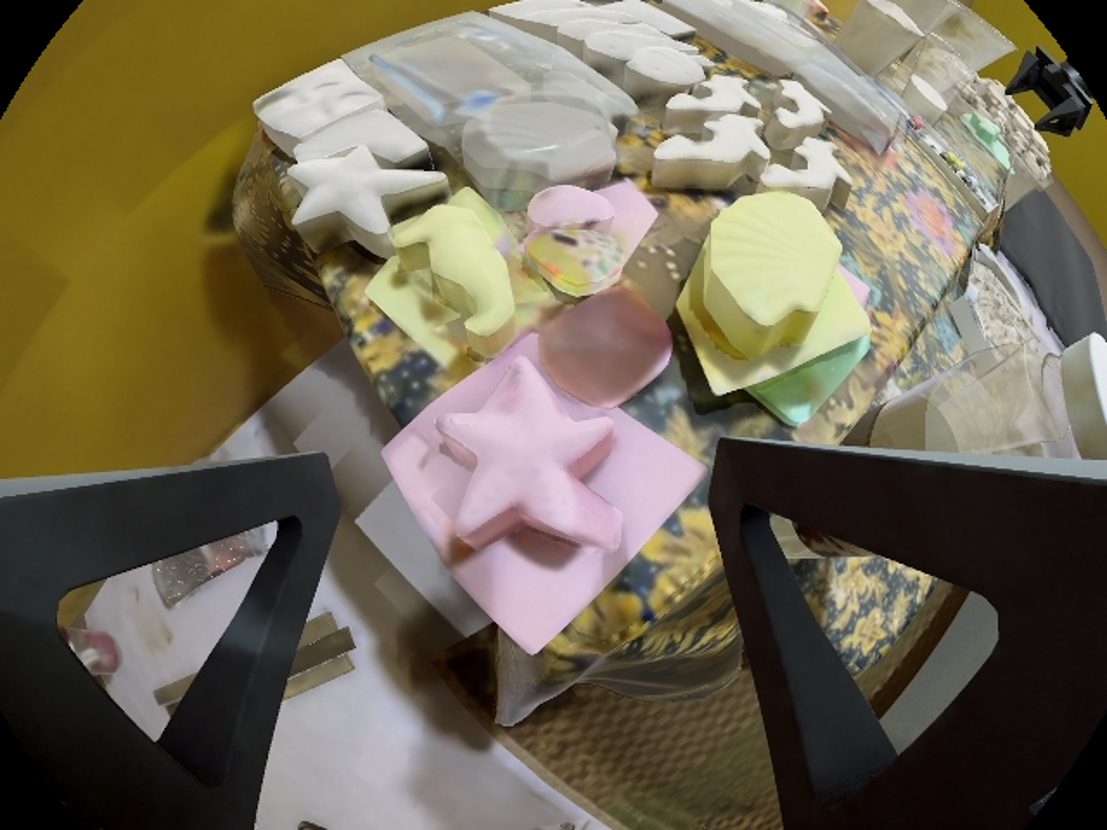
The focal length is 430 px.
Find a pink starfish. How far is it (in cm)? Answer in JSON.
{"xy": [559, 462], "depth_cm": 12.2}
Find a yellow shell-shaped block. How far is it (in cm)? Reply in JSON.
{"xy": [777, 263], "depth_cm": 12.2}
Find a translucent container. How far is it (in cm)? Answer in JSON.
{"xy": [566, 135], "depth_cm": 15.4}
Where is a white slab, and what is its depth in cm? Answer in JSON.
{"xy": [313, 90], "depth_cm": 17.4}
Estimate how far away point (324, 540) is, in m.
0.072
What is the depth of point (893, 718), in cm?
28.7
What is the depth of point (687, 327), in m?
0.143
